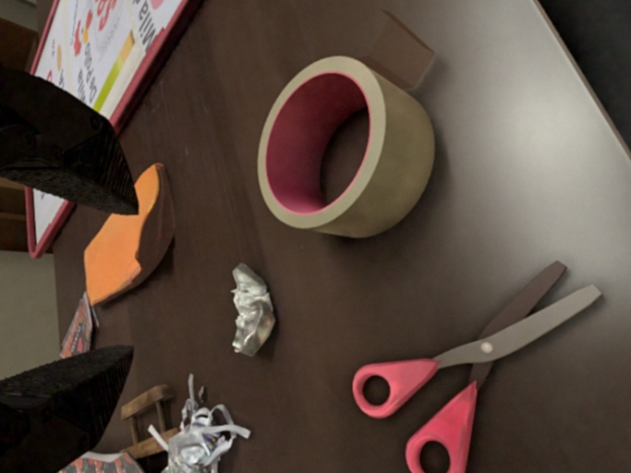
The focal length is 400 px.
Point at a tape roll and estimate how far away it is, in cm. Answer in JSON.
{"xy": [367, 200], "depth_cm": 20.1}
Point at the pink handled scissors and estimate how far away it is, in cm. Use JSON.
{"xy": [451, 422], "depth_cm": 19.9}
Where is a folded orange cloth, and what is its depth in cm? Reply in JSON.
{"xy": [121, 255], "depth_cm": 49.9}
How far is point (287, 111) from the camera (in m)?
0.242
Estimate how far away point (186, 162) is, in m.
0.420
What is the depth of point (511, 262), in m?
0.190
